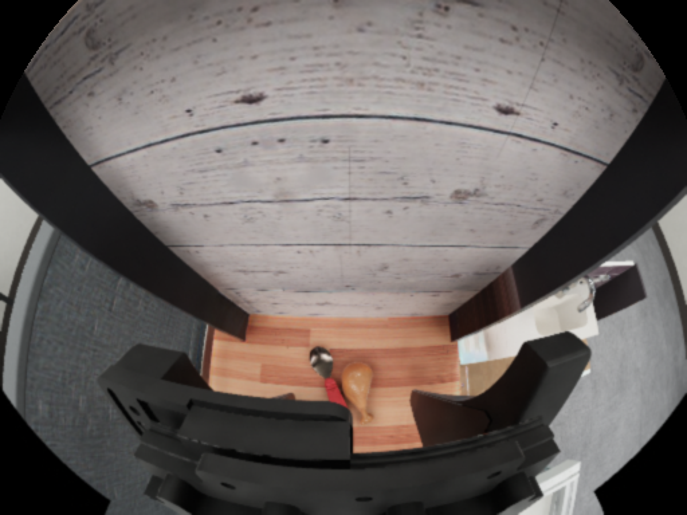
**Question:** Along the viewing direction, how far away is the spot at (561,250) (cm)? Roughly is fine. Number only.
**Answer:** 14

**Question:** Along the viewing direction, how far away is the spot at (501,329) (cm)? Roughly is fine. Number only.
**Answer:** 37

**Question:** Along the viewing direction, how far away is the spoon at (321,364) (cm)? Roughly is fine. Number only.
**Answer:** 36

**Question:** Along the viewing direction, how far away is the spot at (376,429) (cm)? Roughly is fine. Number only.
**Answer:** 31

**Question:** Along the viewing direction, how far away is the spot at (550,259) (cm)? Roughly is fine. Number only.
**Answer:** 15

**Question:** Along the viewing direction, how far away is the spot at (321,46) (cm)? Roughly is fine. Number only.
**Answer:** 7

